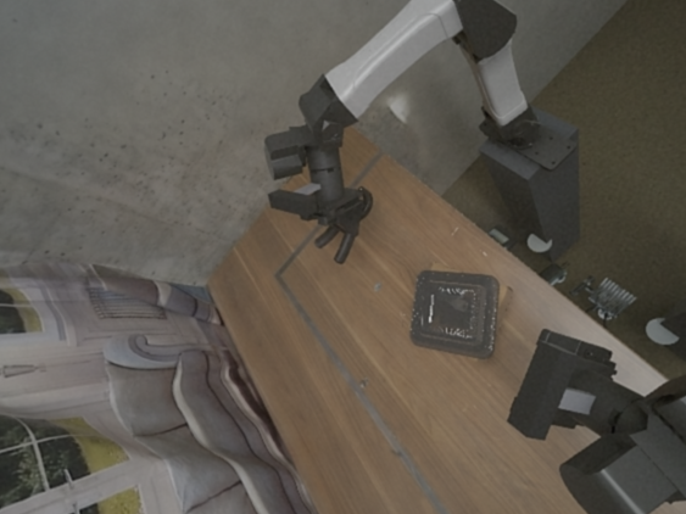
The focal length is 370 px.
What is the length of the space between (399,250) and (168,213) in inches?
26.01

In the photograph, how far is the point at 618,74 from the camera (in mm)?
1568

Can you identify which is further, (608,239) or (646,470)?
(608,239)

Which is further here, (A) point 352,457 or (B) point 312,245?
(B) point 312,245

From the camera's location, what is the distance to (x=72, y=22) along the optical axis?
645 mm

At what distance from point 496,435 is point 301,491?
1.610 feet

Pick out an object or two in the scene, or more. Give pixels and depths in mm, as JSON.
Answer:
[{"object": "clamshell container", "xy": [467, 319], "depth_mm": 658}]

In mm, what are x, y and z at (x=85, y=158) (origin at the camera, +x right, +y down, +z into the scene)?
(-597, -227, 814)

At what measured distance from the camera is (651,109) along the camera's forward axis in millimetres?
1485

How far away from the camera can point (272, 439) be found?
39.02 inches

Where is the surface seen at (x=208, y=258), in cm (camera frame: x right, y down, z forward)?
(-46.6, 0.4, 124.6)

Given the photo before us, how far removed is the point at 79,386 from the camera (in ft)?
2.385

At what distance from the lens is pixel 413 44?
0.489 m

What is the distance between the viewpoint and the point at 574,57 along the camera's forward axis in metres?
1.671

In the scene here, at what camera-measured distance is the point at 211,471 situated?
0.746 meters

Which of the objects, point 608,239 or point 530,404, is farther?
point 608,239

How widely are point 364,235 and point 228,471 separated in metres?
0.631

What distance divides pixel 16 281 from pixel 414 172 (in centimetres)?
137.6
